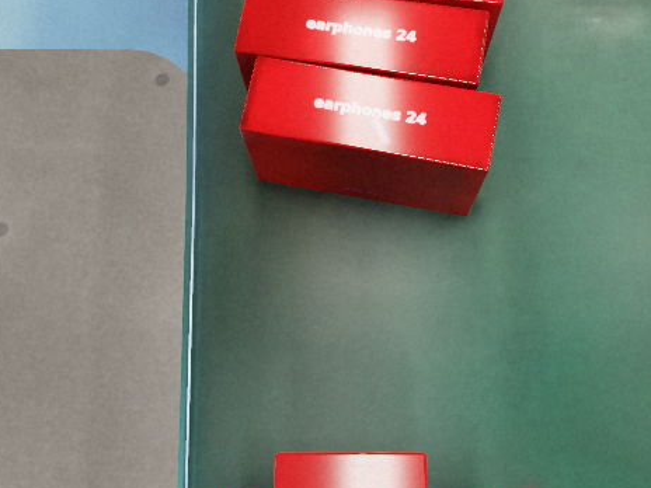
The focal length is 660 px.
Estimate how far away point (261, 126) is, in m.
0.322
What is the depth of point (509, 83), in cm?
38.9
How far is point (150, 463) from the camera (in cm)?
54.1
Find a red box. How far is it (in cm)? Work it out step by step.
Location: (352, 145)
Edge pixels: (242, 115), (491, 157)
Size in the image = sqrt((491 - 242)^2 + (157 - 115)^2) = 253 px
Actual size: about 12.1 cm
Distance from the camera = focal length * actual size / size in the image = 660 * 12.1 / 253 = 31.6 cm
